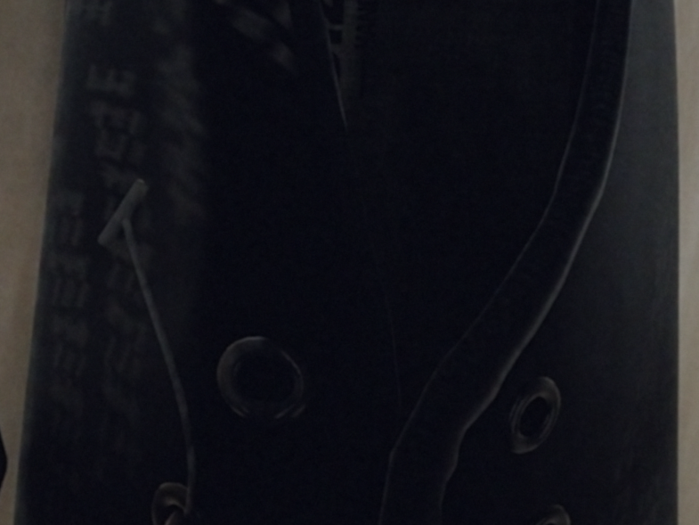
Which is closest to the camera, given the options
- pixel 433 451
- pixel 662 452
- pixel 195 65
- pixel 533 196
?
pixel 433 451

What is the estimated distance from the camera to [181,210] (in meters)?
0.09

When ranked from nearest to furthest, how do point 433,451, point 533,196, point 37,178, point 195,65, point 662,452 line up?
point 433,451, point 195,65, point 662,452, point 533,196, point 37,178

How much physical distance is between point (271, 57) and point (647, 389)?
0.05m

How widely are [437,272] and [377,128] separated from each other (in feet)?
0.07

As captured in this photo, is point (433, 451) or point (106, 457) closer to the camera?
point (433, 451)

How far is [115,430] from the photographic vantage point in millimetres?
99

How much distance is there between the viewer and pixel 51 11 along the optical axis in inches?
7.03

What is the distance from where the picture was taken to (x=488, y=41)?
0.15 metres

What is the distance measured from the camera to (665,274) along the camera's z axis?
114mm

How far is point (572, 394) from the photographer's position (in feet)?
0.28

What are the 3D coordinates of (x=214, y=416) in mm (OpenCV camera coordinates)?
(-11, 12, 81)

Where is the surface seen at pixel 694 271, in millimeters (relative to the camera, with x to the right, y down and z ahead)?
(59, 2, 177)

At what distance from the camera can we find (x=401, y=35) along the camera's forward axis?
15.3 cm

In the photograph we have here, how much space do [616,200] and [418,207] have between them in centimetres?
6.6

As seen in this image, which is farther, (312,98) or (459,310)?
(459,310)

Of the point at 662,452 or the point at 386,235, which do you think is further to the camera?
the point at 386,235

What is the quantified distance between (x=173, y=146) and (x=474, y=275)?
0.07 m

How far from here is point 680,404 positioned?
0.18 m

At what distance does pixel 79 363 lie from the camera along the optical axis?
0.359 feet

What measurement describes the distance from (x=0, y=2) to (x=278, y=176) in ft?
0.37

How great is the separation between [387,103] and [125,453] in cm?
7.5

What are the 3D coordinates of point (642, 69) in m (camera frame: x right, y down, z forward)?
(0.027, -0.018, 0.094)
